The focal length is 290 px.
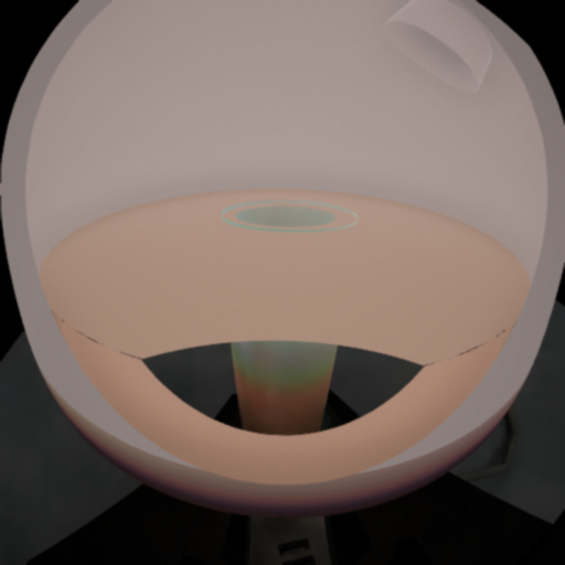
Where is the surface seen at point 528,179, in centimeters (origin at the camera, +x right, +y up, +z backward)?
(4.1, 1.7, -3.3)

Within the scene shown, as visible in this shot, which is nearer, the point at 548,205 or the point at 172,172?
the point at 548,205

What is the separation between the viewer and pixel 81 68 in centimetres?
2.9

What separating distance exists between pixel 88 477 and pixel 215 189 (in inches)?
7.18

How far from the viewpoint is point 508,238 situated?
43mm

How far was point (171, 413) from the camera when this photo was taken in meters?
0.02

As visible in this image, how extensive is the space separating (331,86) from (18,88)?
1.25 metres

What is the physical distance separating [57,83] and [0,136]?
1.59m

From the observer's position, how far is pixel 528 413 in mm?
170

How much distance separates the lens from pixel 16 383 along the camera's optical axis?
0.17m

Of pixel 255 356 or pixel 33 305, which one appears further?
pixel 255 356

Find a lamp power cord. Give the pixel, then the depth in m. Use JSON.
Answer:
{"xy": [472, 477], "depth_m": 0.111}

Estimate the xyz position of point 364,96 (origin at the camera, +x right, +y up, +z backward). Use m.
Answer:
(0.022, 0.050, -0.064)

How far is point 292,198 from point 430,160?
3.8 centimetres

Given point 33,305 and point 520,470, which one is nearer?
point 33,305

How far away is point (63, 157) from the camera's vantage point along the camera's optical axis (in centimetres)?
3.9

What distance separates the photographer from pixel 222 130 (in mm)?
76

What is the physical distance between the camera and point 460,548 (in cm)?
2.1
